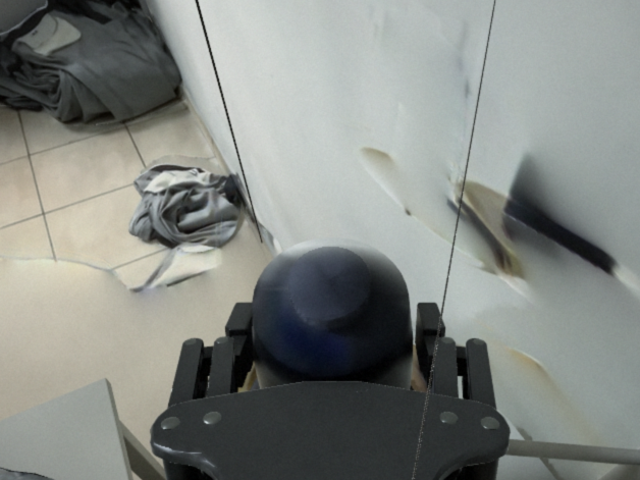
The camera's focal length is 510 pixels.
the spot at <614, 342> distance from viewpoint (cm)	30.9
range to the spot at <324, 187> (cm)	77.8
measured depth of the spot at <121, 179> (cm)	185.4
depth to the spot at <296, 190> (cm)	95.5
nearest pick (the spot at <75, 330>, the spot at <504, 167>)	spot at <504, 167>
